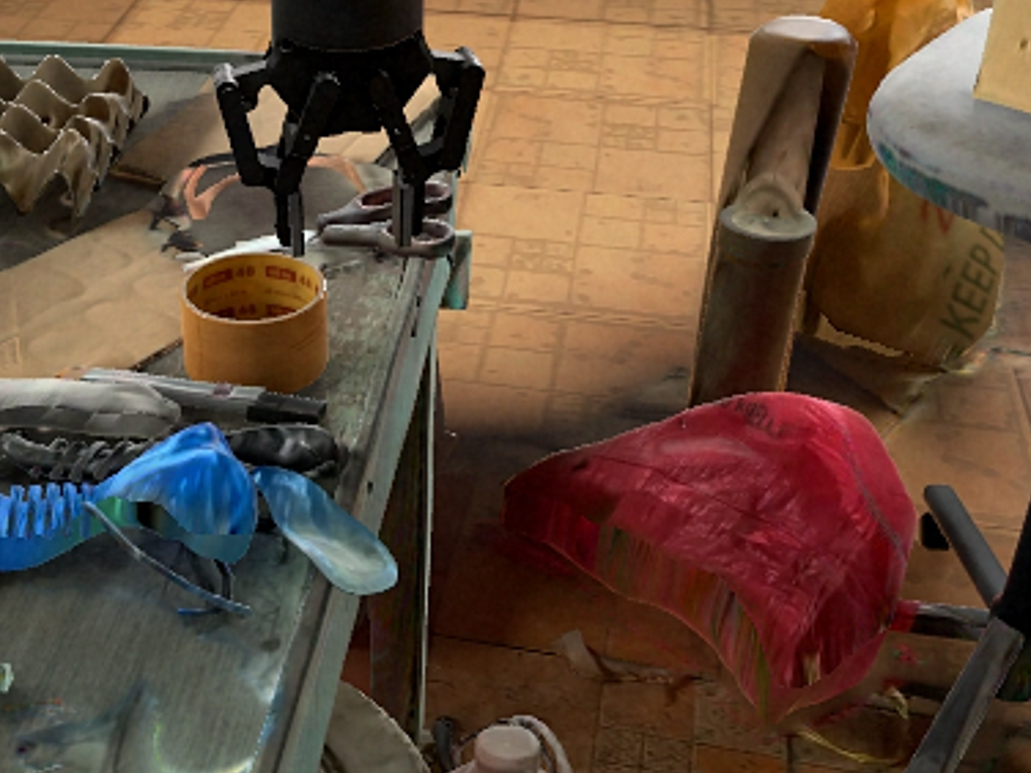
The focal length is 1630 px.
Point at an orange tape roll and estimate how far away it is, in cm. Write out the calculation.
Position in the image: (220, 300)
Opposite edges: (181, 323), (325, 323)
Size in the image = 325 - 181 = 144 px
Real size ~ 7.6 cm
Depth = focal length * real size / size in the image = 1630 * 7.6 / 144 = 86.0 cm
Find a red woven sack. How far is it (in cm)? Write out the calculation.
Position in the image: (788, 582)
Opposite edges: (628, 430), (891, 627)
Size in the image = sqrt((891 - 628)**2 + (627 - 430)**2) = 329 px
Real size ~ 32.2 cm
Depth = focal length * real size / size in the image = 1630 * 32.2 / 329 = 159.5 cm
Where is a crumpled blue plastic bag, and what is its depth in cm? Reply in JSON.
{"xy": [193, 470], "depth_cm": 73.4}
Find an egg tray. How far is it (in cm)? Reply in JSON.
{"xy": [45, 116], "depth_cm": 108.3}
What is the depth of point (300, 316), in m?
0.844
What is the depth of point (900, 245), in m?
2.049
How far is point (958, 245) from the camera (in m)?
2.048
